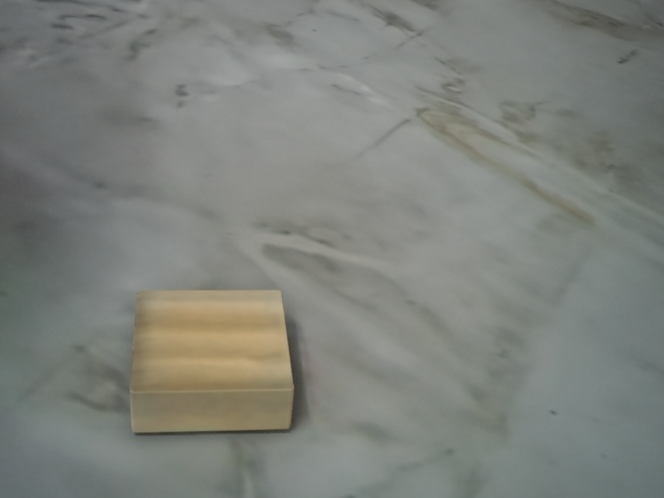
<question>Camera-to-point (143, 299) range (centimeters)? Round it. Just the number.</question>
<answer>21</answer>
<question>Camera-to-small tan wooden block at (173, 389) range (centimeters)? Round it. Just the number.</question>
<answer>18</answer>
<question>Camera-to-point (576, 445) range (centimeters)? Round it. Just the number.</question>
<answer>20</answer>
